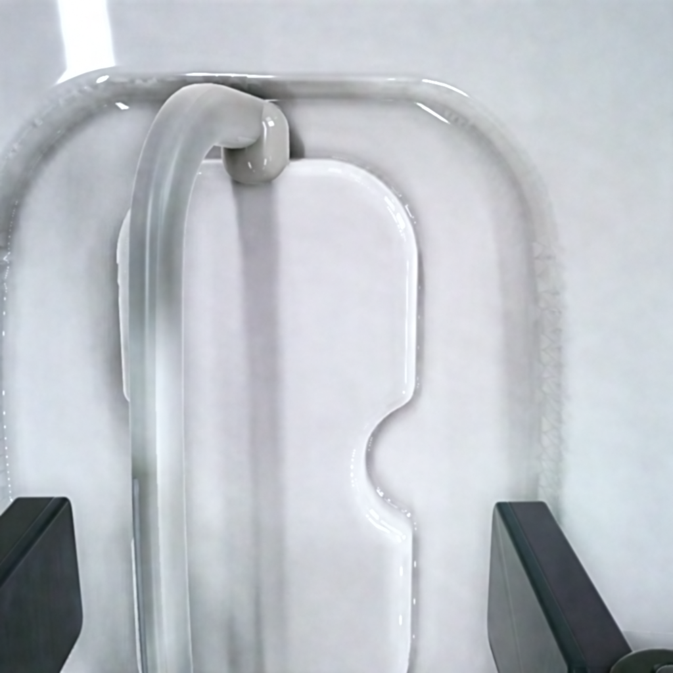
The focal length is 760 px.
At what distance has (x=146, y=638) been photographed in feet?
0.304

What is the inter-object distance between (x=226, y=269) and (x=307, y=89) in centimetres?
3.1

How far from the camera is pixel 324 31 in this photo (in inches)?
4.42

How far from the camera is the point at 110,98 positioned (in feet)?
0.391

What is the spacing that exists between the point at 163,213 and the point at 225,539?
6.2 centimetres

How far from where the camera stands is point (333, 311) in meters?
0.119

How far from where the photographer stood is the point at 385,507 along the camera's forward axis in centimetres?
13.1

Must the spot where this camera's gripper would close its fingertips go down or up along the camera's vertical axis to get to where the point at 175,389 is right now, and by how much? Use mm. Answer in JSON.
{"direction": "up", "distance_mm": 25}

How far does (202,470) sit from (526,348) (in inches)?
2.28

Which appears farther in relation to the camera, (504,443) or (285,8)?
(504,443)

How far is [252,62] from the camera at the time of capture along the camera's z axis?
0.113 m

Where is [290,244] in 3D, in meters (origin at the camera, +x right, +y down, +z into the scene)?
(-0.007, -0.014, 0.117)

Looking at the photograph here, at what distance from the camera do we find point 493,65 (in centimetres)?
11.3

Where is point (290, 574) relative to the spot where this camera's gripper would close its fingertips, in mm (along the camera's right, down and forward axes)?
(0, 9, 15)

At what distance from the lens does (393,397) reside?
0.401ft

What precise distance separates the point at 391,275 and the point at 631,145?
4.1 centimetres

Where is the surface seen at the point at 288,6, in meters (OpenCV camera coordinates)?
(-0.007, -0.049, 0.112)

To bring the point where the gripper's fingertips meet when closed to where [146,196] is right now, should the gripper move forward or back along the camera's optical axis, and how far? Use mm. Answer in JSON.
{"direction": "back", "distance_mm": 26}

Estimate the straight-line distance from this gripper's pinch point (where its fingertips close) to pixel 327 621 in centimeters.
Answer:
2.5

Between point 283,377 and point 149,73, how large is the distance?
0.166ft

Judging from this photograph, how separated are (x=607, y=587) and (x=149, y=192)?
0.323ft

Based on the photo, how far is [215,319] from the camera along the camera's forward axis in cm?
12.0

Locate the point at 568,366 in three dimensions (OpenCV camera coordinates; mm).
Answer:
(37, 5, 122)
